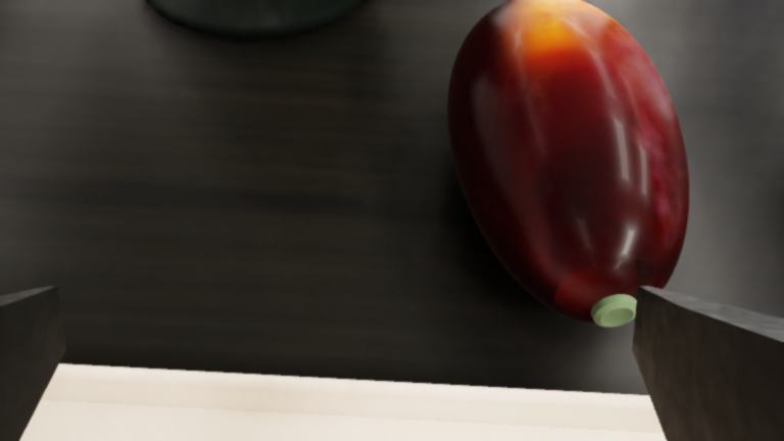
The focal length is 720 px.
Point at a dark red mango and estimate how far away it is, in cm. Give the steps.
Location: (519, 98)
Edges: (464, 196), (679, 124)
Span in the image = sqrt((679 - 464)**2 + (196 - 124)**2) = 227 px
Physical span ~ 6.1 cm
Depth = focal length * physical span / span in the image = 720 * 6.1 / 227 = 19.3 cm
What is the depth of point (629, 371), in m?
0.205
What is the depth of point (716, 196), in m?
0.254
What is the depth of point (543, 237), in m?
0.183
